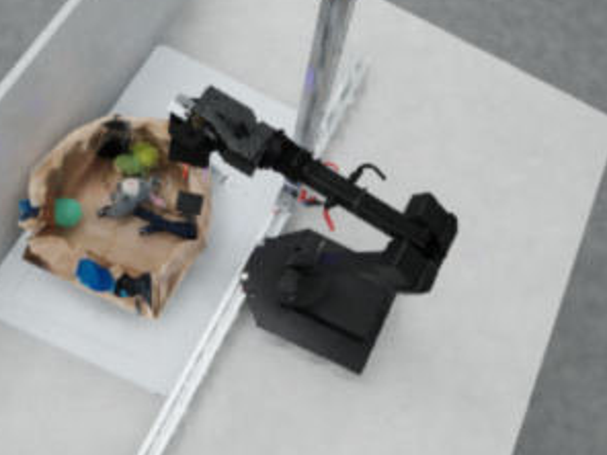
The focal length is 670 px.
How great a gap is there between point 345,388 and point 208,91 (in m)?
0.523

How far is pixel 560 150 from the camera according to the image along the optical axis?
1.241m

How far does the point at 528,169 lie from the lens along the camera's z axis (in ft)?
3.987

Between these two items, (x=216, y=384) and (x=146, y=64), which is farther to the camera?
(x=146, y=64)

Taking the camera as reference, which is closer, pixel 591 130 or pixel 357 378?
pixel 357 378

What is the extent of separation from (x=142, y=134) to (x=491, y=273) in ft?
1.987

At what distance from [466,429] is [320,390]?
238 mm

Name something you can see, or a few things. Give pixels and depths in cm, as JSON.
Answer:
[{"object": "gray plush animal", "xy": [146, 189], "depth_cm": 106.7}]

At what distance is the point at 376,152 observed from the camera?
3.899ft

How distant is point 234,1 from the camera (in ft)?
4.185

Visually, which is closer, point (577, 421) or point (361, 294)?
point (361, 294)

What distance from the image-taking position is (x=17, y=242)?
1.046 metres

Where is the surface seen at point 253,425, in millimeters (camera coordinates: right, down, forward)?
(-71, 291, 983)

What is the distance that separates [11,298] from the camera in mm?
1014

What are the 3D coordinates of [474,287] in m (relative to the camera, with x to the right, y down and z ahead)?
(0.292, 0.103, 1.109)

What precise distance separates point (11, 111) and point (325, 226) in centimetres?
48.2

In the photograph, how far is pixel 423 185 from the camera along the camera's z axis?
46.23 inches

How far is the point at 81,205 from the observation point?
1077 millimetres
